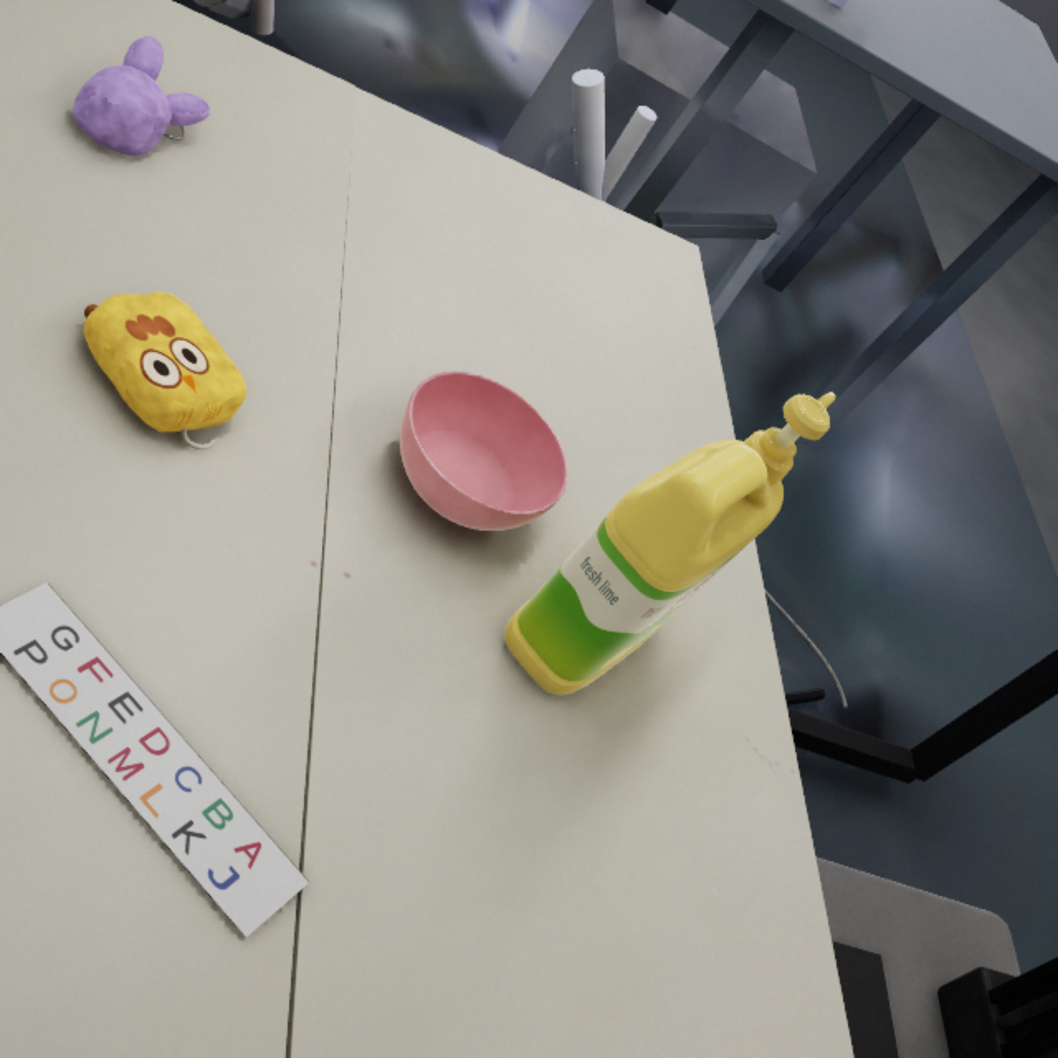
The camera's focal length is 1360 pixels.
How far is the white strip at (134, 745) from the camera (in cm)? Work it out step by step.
Physical size ≈ 23.1 cm
Edge pixels: (8, 601), (277, 909)
Apparent size = √((277 - 8)² + (909 - 601)²) = 409 px
Distance from the camera = focal length · physical size / apparent size = 1360 · 23.1 / 409 = 76.8 cm
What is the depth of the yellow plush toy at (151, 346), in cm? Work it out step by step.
Physical size ≈ 10.8 cm
Edge pixels: (111, 296), (214, 425)
Apparent size = √((214 - 111)² + (425 - 296)²) = 165 px
Distance from the camera = focal length · physical size / apparent size = 1360 · 10.8 / 165 = 89.0 cm
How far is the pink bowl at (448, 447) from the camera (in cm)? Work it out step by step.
Physical size ≈ 13.4 cm
Edge pixels: (414, 390), (540, 515)
Apparent size = √((540 - 414)² + (515 - 390)²) = 177 px
Distance from the camera = focal length · physical size / apparent size = 1360 · 13.4 / 177 = 103.0 cm
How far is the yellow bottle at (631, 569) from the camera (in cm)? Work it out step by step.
Physical size ≈ 26.9 cm
Edge pixels: (525, 670), (814, 399)
Apparent size = √((814 - 525)² + (670 - 399)²) = 396 px
Distance from the camera = focal length · physical size / apparent size = 1360 · 26.9 / 396 = 92.4 cm
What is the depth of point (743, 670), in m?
1.073
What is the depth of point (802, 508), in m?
2.641
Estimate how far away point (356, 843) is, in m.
0.799
